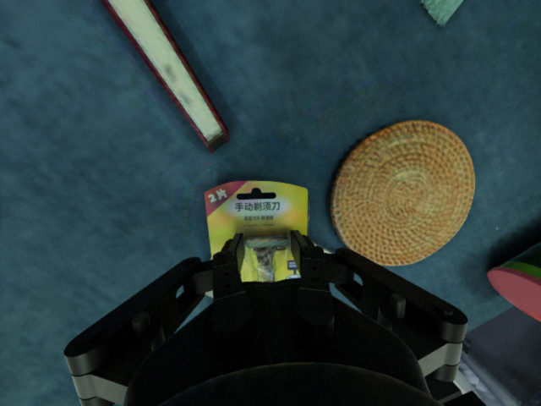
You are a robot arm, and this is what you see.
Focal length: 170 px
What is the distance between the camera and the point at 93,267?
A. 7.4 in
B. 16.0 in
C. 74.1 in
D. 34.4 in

A. 7.4 in

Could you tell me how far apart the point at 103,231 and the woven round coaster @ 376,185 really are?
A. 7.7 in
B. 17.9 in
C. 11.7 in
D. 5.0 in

C. 11.7 in

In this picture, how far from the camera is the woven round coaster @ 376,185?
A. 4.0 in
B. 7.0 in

B. 7.0 in

